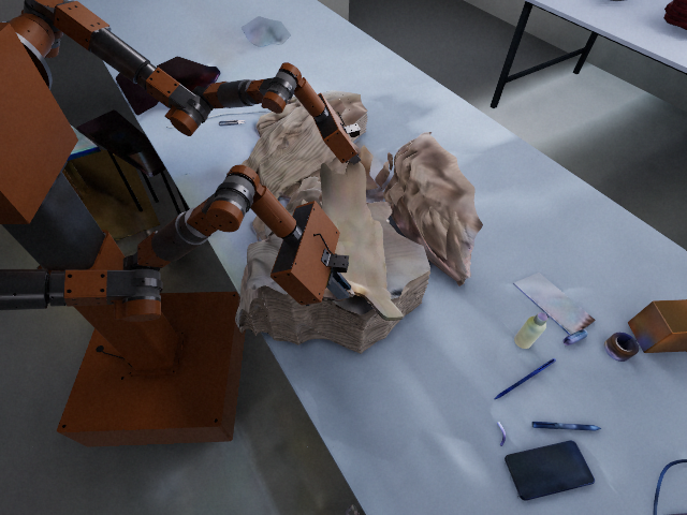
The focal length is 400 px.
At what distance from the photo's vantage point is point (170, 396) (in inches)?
57.75

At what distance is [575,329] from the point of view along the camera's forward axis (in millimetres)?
1058

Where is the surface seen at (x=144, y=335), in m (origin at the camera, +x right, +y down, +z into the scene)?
(-0.644, 0.252, 1.308)

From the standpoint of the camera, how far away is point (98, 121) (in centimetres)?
193.4

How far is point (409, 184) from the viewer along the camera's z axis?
1.13 m

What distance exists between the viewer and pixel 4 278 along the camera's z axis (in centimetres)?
62.8

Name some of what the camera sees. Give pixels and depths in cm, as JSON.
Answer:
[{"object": "dark stool", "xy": [144, 159], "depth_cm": 177.2}, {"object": "black phone", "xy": [538, 479], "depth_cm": 83.9}, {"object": "stacked knitwear", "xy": [303, 328], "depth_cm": 98.1}]

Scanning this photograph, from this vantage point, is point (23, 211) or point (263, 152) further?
point (263, 152)

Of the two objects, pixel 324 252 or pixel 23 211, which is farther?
pixel 23 211

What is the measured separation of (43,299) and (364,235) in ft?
2.10

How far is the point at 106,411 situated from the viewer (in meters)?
1.43

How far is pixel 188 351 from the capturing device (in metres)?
1.57

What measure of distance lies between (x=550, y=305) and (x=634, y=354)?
0.22 m

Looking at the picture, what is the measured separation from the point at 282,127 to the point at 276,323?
0.74 m

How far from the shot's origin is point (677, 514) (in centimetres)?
80.7

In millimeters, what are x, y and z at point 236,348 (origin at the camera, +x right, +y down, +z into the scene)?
(-442, 375, 1673)

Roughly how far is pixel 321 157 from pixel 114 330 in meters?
0.86
